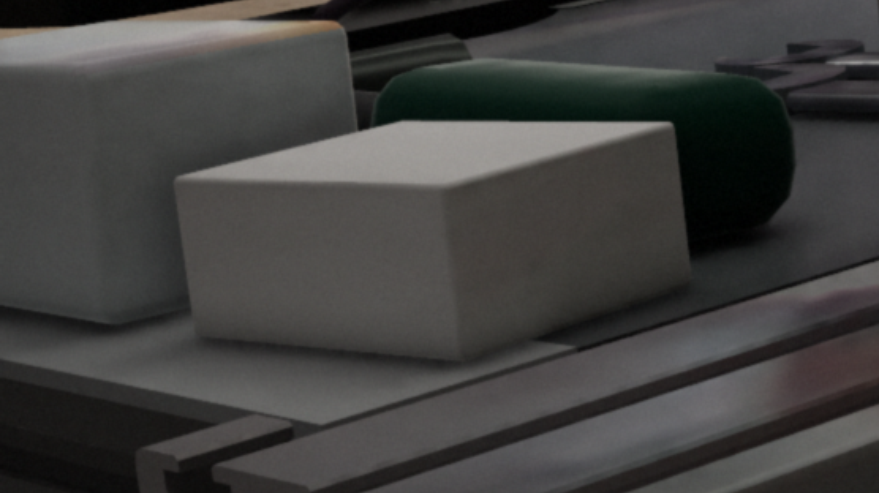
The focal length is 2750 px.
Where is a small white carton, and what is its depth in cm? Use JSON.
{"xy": [574, 252], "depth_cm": 39.2}
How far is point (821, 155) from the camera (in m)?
0.515
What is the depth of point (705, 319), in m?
0.388
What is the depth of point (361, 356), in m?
0.393
